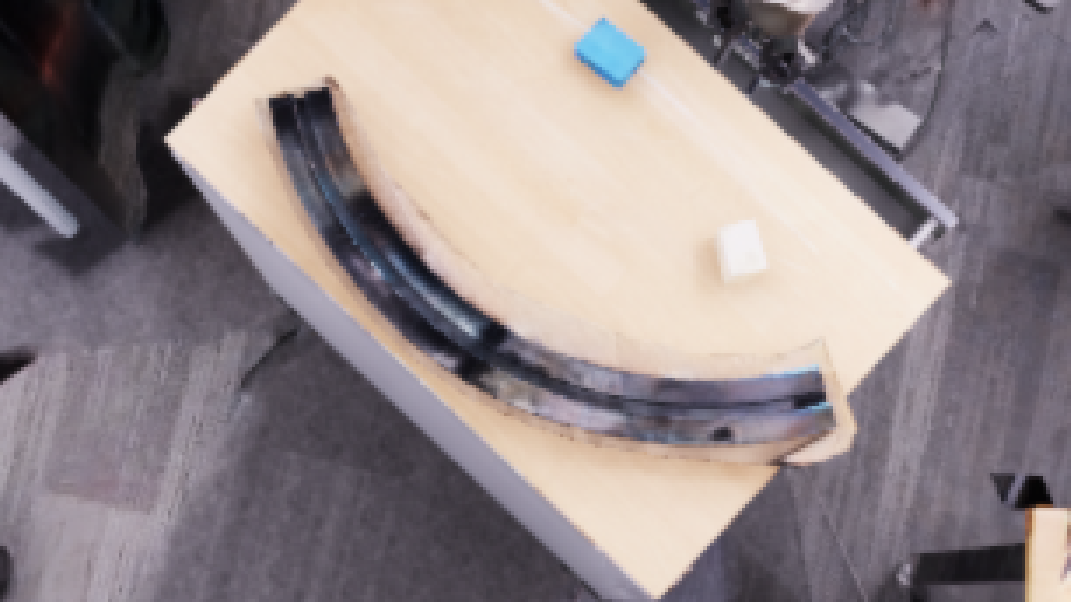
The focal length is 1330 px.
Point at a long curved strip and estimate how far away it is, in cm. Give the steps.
Location: (708, 407)
Edge pixels: (277, 170), (820, 461)
Span in the image = √((820 - 277)² + (461 - 170)²) = 616 px
Physical span ≈ 61.4 cm
Depth = focal length × physical span / span in the image = 1330 × 61.4 / 616 = 132.6 cm
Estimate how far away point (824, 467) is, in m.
2.27
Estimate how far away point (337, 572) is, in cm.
224.5
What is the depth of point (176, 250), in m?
2.29
